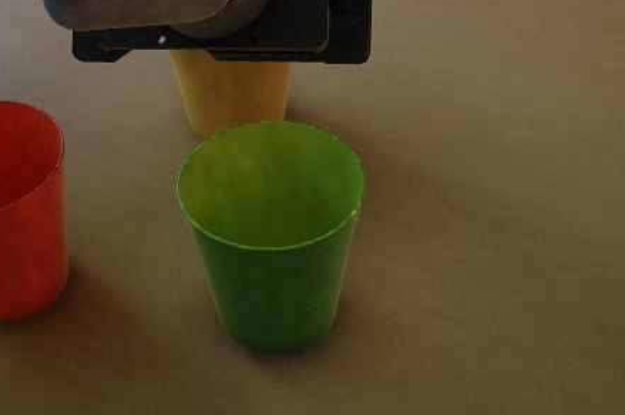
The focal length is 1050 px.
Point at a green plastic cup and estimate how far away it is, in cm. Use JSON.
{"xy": [279, 230], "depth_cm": 48.8}
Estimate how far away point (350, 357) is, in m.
0.460
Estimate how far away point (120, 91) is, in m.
0.617
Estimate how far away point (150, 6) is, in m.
0.368
